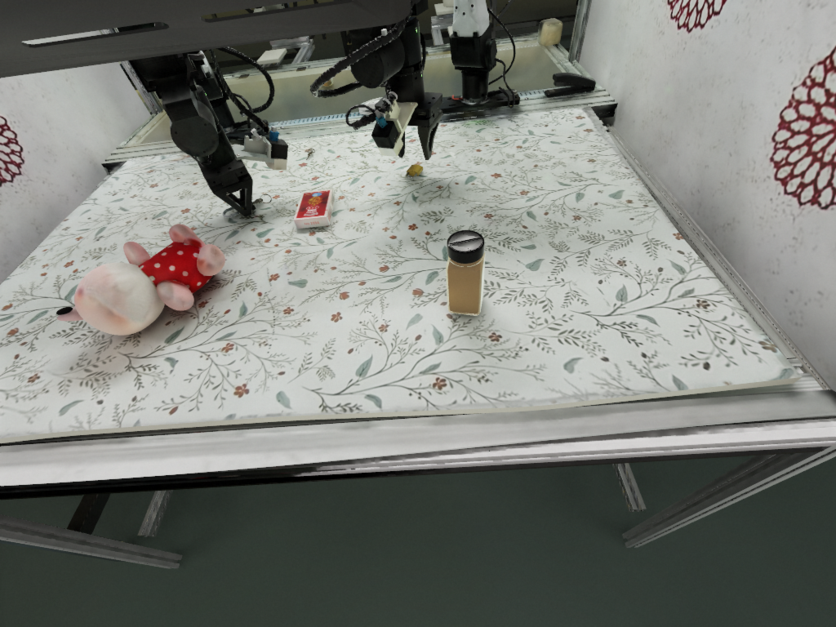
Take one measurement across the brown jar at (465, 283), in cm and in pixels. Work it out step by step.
Real span ≈ 4.5 cm
Edge pixels: (446, 283), (484, 283)
Span in the image = 484 - 446 = 38 px
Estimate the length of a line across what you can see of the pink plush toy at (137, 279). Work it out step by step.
Real span ≈ 11.1 cm
Edge pixels: (123, 248), (155, 319)
Span in the image = √((155 - 123)² + (319 - 248)²) = 78 px
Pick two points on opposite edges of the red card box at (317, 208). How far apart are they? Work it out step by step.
Real span ≈ 6.4 cm
Edge pixels: (296, 210), (332, 207)
Span in the image = √((332 - 296)² + (210 - 207)²) = 36 px
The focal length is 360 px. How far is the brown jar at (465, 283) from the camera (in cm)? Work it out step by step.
Depth = focal length × real span / span in the image = 360 × 4.5 / 38 = 42.6 cm
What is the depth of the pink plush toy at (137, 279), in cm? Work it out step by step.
Depth = focal length × real span / span in the image = 360 × 11.1 / 78 = 51.2 cm
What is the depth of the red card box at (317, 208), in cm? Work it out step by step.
Depth = focal length × real span / span in the image = 360 × 6.4 / 36 = 64.0 cm
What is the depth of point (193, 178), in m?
0.800
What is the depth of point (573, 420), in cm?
38.8
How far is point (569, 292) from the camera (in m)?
0.486
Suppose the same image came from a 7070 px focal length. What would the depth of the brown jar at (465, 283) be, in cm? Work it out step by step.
Depth = focal length × real span / span in the image = 7070 × 4.5 / 38 = 837.2 cm
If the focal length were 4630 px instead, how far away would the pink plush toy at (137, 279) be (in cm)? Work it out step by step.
Depth = focal length × real span / span in the image = 4630 × 11.1 / 78 = 658.9 cm
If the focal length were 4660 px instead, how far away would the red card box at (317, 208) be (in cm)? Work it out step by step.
Depth = focal length × real span / span in the image = 4660 × 6.4 / 36 = 828.4 cm
